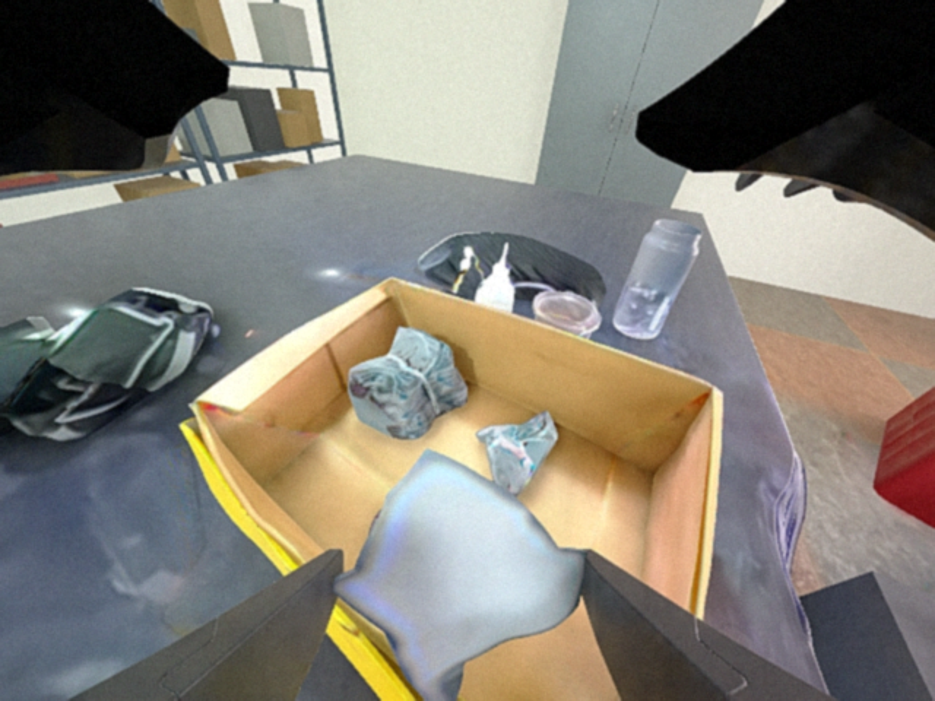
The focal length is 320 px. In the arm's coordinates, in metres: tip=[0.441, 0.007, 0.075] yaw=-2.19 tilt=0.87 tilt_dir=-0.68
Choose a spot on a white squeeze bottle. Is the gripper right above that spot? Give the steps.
White squeeze bottle: pixel (497, 295)
Spot straight below the gripper: (447, 639)
Error right in the image ≈ 0.050 m
Error up in the image ≈ 0.335 m
Image right, in the arm's axes = (cos(yaw), sin(yaw)) = (cos(-2.19), sin(-2.19)) = (-0.580, -0.814)
Image up, in the arm's axes = (-sin(yaw), cos(yaw)) = (0.814, -0.580)
Move = error right * image right + error up * image up = 0.050 * (-0.580, -0.814) + 0.335 * (0.814, -0.580) = (0.244, -0.235) m
New position = tip + move = (0.441, 0.007) + (0.244, -0.235) = (0.685, -0.228) m
Distance to move = sqrt(0.244^2 + (-0.235)^2) = 0.339 m
Lined up (within 0.02 m)? 0.339 >= 0.02, so no
